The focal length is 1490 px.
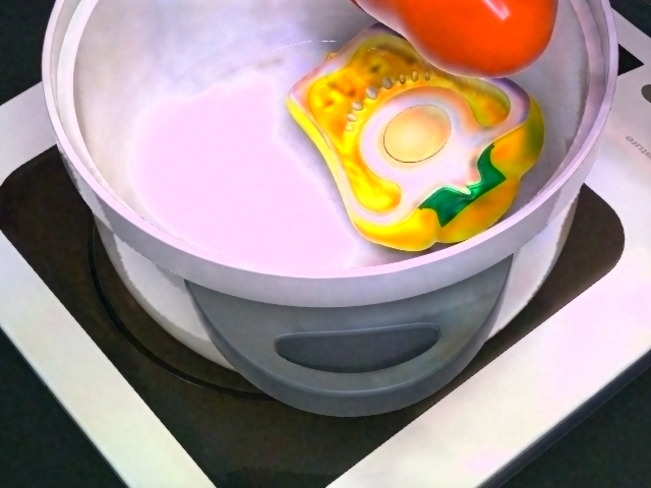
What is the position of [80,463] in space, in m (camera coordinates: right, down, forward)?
(-0.058, 0.052, 0.355)

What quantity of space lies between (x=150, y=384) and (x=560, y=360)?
0.090m

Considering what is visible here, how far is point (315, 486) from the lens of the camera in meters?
0.311

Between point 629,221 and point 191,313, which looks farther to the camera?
point 629,221

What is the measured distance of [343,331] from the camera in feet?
0.900

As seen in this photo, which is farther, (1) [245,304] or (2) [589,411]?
(2) [589,411]

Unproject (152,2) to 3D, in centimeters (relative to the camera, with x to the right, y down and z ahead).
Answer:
(-4.0, -5.5, 34.1)

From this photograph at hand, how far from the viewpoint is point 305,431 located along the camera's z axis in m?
0.319

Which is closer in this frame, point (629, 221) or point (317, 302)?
point (317, 302)

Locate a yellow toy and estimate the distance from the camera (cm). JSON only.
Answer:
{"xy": [420, 126], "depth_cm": 33.5}

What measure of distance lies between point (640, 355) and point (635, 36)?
0.344 ft

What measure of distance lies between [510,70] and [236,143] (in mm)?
140

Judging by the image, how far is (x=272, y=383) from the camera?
0.891 feet

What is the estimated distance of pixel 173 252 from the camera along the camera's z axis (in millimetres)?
276

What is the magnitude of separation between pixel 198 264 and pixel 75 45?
2.57 inches

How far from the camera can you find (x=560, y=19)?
0.323 m

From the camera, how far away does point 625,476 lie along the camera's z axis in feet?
1.143

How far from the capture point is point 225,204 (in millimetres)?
349
